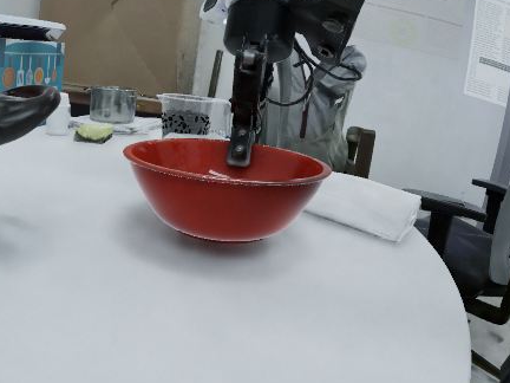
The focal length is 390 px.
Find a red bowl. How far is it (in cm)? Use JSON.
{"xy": [169, 173], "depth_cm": 23.7}
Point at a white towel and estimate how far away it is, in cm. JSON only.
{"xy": [394, 218], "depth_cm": 39.1}
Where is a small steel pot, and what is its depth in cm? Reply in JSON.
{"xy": [104, 109], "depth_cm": 70.8}
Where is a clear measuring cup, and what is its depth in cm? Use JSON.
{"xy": [206, 108], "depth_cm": 57.2}
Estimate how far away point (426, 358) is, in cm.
19.1
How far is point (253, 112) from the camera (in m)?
0.348
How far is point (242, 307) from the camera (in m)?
0.230
